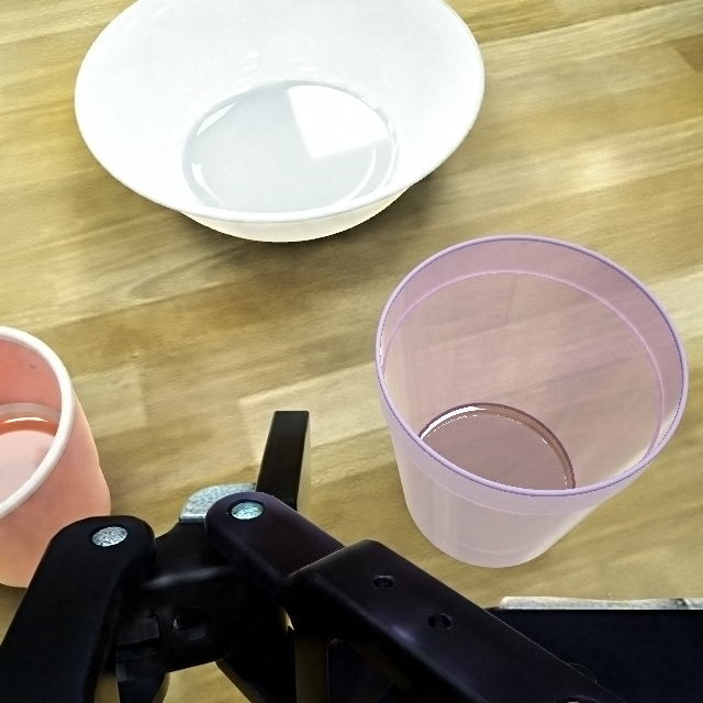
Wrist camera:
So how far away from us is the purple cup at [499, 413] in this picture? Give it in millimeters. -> Looks like 261 millimeters.
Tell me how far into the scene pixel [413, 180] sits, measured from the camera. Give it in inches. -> Estimated at 10.4 inches.
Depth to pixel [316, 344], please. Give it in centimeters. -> Its depth is about 28.7 centimeters.
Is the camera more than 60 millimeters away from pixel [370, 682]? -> yes
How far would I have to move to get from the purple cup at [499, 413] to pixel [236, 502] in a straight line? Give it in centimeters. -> I get 16.3 centimeters.
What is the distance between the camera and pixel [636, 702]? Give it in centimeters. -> 8.0 centimeters, roughly.
